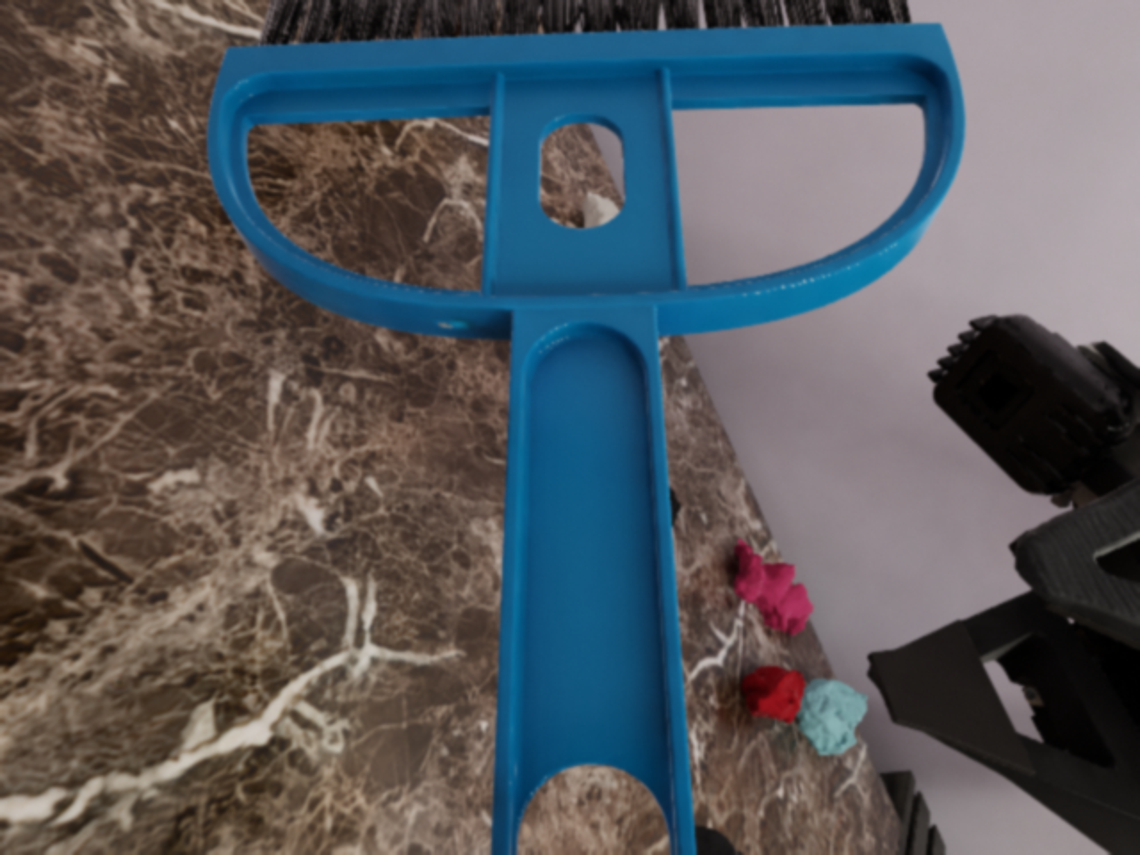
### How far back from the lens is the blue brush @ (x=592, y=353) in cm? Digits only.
9.9

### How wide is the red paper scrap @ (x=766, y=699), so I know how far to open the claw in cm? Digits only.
3.5

